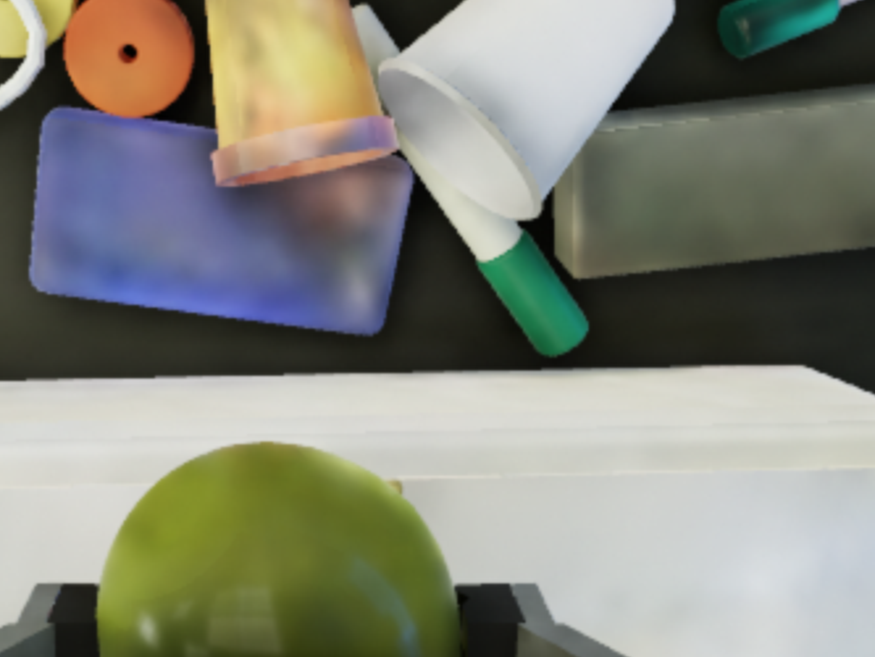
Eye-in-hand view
[request] How far does the TCP still need to travel forward to reach the level of the white cup at pixel (x=574, y=9) in m?
[reply] 0.097 meters
[request] Tell me how to nudge the arm so it's aiming right at the orange disc at pixel (x=137, y=19). (Unit: m)
[reply] 0.041 meters left, 0.109 meters up
[request] From the tips of the fingers, how far forward along the approach axis is the yellow-orange tapered container at pixel (x=311, y=80) in m?
[reply] 0.092 meters
[request] To aim at the yellow-orange tapered container at pixel (x=311, y=80), where should the TCP go, across and up or down in m?
[reply] 0.006 meters right, 0.094 meters up
[request] Along the approach vector, what's the offset from the TCP to the orange disc at pixel (x=137, y=19) in m?
[reply] 0.131 meters
[request] Looking at the wrist feed, should the fingers be moved up or down to point at the white cup at pixel (x=574, y=9)?
[reply] Up
[request] Should the TCP slide left or right to align with the white cup at pixel (x=574, y=9)?
[reply] Right
